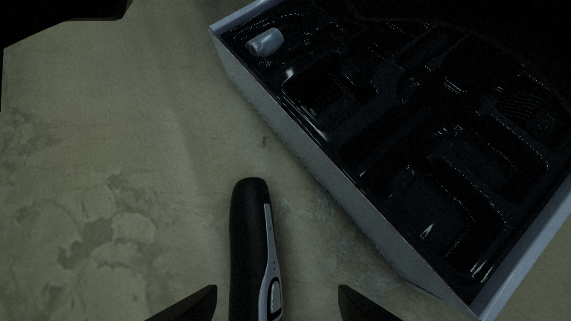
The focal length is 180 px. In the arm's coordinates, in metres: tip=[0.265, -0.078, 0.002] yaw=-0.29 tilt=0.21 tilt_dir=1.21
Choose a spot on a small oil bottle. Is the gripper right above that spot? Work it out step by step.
Small oil bottle: at (274, 41)
Spot straight below the gripper: (279, 272)
Gap right in the image ≈ -0.006 m
Gap up in the image ≈ 0.187 m
Image right, in the arm's axes = (cos(yaw), sin(yaw)) = (cos(-0.29), sin(-0.29)) = (0.958, -0.286)
Image up, in the arm's axes = (-sin(yaw), cos(yaw)) = (0.286, 0.958)
Move = gap right × image right + gap up × image up = -0.006 × (0.958, -0.286) + 0.187 × (0.286, 0.958) = (0.048, 0.181) m
Goal = tip + move = (0.265, -0.078) + (0.048, 0.181) = (0.313, 0.103) m
Distance to move = √(0.048² + 0.181²) = 0.187 m
Lined up (within 0.02 m)? 0.187 ≥ 0.02, so no
